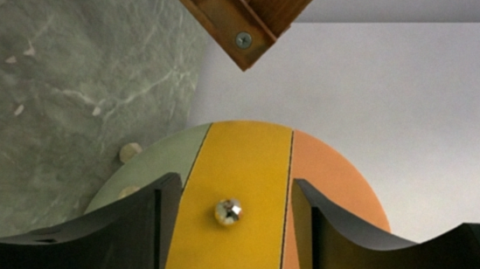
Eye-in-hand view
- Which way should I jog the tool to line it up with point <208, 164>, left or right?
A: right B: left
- B
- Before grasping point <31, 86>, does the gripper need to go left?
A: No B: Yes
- B
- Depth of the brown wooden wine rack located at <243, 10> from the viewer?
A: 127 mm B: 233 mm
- A
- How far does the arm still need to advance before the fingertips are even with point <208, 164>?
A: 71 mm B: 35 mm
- A
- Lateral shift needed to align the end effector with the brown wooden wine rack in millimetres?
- right by 2 mm
